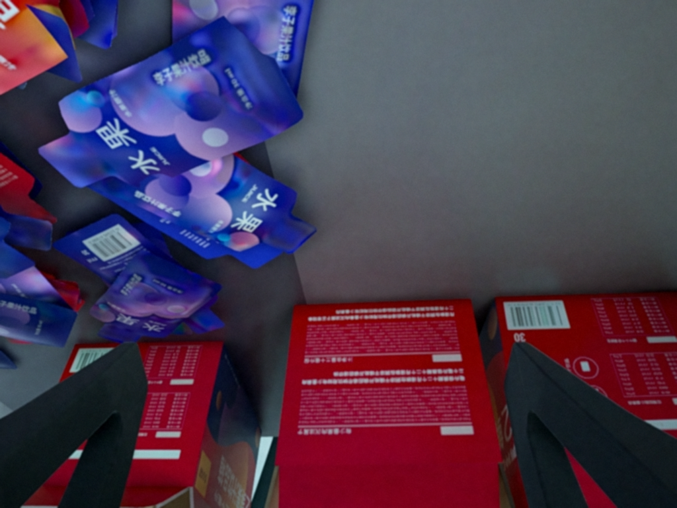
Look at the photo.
1. The point at <520, 458> or the blue sachet at <199, 197>, which one's closer?
A) the point at <520, 458>
B) the blue sachet at <199, 197>
A) the point at <520, 458>
2. Figure out whether the point at <28, 421> or the point at <377, 307> is nearer the camera.
A) the point at <28, 421>
B) the point at <377, 307>
A) the point at <28, 421>
3. For this image, determine the depth of the point at <641, 495>.
A) 6.9 cm
B) 4.7 cm
A) 6.9 cm
4. Distance of the point at <199, 391> from the lens?
A) 29.2 cm
B) 18.3 cm
C) 73.8 cm
D) 46.4 cm
D) 46.4 cm
5. For this image, determine the depth of the point at <85, 122>.
A) 27.4 cm
B) 86.0 cm
C) 48.6 cm
A) 27.4 cm
